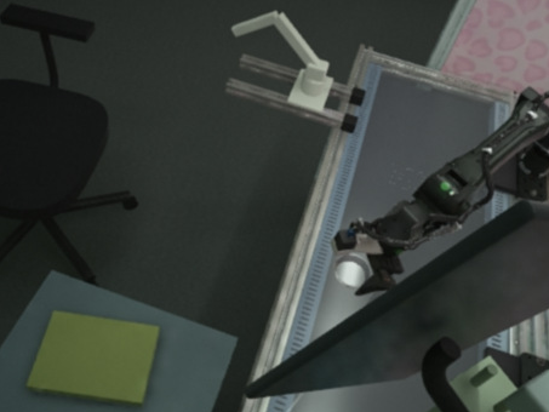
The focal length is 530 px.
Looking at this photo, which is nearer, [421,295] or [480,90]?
[421,295]

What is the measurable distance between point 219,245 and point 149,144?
1.873 ft

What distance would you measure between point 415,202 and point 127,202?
1301 millimetres

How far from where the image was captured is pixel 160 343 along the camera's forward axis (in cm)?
105.2

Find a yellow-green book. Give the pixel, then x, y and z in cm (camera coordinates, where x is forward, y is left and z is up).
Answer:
[106, 347], at (100.4, 32.1, -26.8)

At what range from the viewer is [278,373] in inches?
14.61

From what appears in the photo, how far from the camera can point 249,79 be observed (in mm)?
2569

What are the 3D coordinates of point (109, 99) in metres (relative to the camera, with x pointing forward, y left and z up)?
(2.338, 0.738, 0.475)

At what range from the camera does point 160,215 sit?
201.5cm

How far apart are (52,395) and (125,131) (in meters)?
1.461

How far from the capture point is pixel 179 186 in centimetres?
211.3

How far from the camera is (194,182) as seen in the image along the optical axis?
213.6 centimetres

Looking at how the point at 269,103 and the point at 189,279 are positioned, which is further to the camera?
the point at 189,279

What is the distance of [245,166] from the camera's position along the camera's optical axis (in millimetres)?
2230

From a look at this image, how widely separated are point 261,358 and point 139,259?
1042 millimetres

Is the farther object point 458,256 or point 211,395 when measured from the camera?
point 211,395

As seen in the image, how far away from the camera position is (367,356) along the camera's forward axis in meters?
0.378

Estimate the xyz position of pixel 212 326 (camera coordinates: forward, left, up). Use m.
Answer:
(1.783, 0.208, -0.403)
